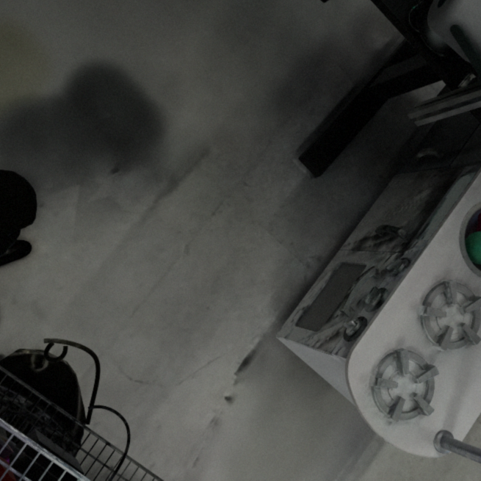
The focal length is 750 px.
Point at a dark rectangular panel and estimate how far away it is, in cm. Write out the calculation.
Pixel: (331, 299)
Edges: (303, 345), (368, 252)
Size in the image = sqrt((368 - 303)^2 + (345 - 252)^2) = 113 px
Real size: about 26.1 cm
Distance = focal length * real size / size in the image = 750 * 26.1 / 113 = 173.2 cm
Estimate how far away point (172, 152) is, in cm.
180.0
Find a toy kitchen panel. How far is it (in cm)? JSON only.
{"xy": [410, 211], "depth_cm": 165.8}
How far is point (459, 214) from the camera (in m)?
1.491
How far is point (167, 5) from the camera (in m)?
1.818
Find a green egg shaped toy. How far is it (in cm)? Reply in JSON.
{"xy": [476, 248], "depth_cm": 147.8}
